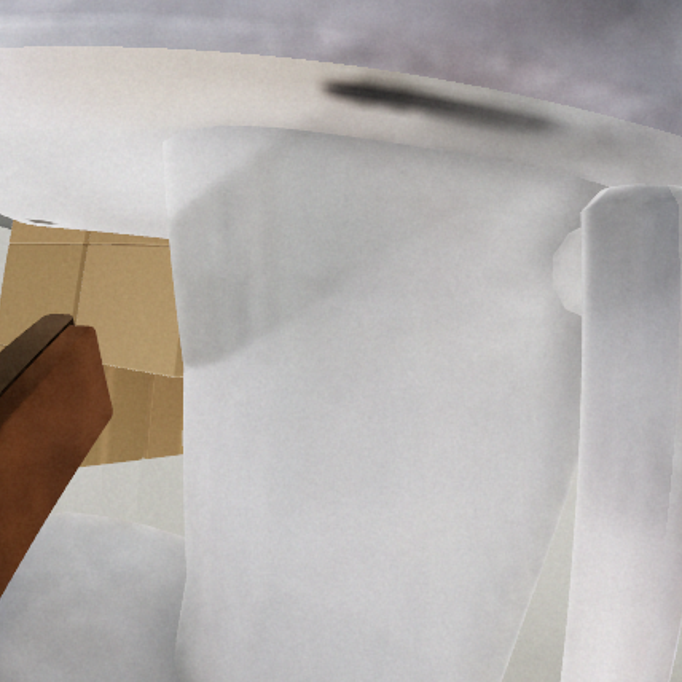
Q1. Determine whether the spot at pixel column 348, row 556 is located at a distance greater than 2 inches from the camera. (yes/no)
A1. Yes.

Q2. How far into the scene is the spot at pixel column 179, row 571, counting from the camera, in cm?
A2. Around 8.9 centimeters.

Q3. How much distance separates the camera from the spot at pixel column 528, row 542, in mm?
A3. Around 65 millimeters.

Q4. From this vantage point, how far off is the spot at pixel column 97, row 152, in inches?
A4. Around 2.9 inches.

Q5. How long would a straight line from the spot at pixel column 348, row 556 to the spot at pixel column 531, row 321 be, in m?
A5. Around 0.032 meters.

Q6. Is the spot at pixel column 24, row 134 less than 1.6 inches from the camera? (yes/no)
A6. No.

